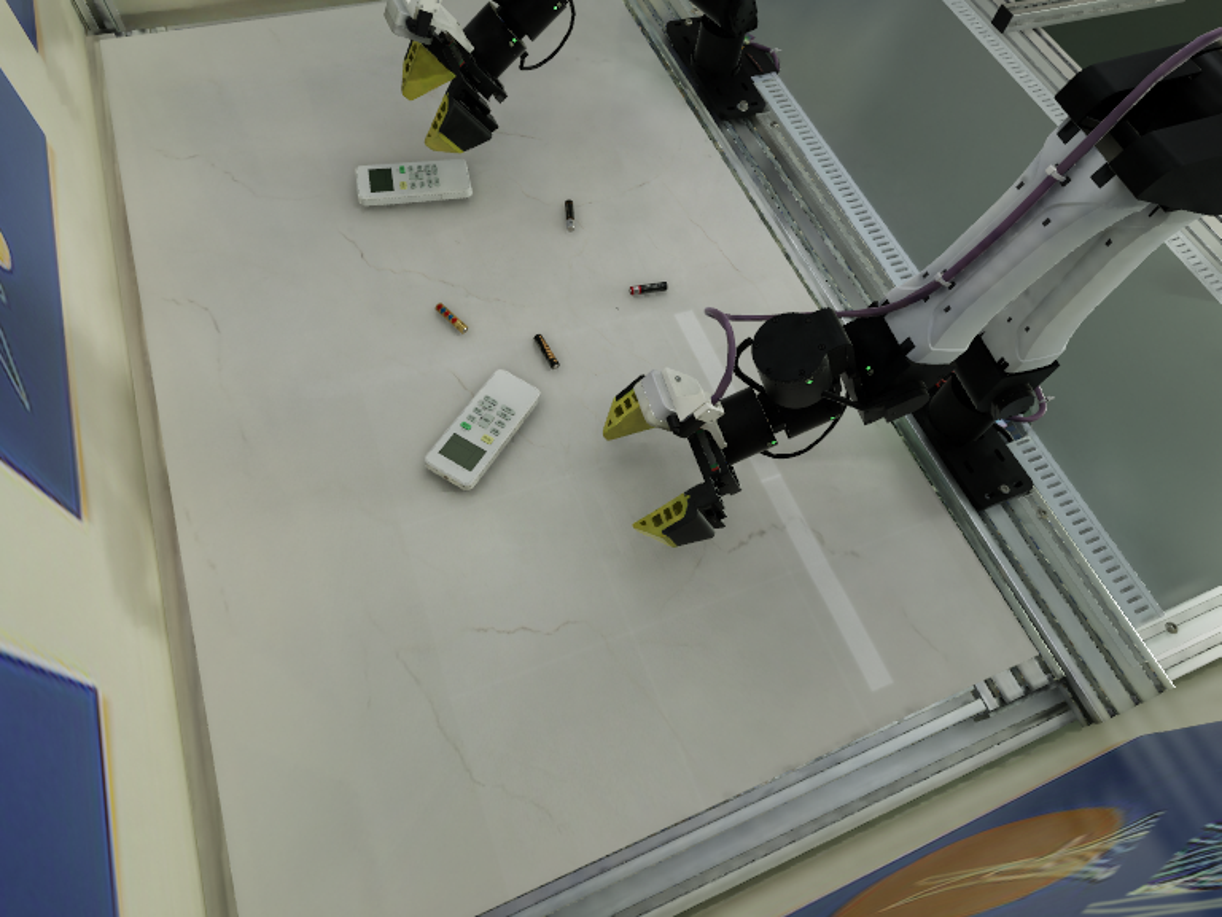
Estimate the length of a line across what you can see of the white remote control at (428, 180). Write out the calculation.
True span ≈ 13.0 cm
Edge pixels: (356, 186), (469, 177)
Span in pixels = √((469 − 356)² + (186 − 177)²) = 113 px
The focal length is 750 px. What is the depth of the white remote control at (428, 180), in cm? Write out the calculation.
Distance from the camera = focal length × true span / span in pixels = 750 × 13.0 / 113 = 86.3 cm
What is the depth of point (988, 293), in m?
0.535
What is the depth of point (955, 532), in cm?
75.7
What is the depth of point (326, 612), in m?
0.657
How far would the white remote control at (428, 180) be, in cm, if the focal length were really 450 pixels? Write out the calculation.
Distance from the camera = focal length × true span / span in pixels = 450 × 13.0 / 113 = 51.8 cm
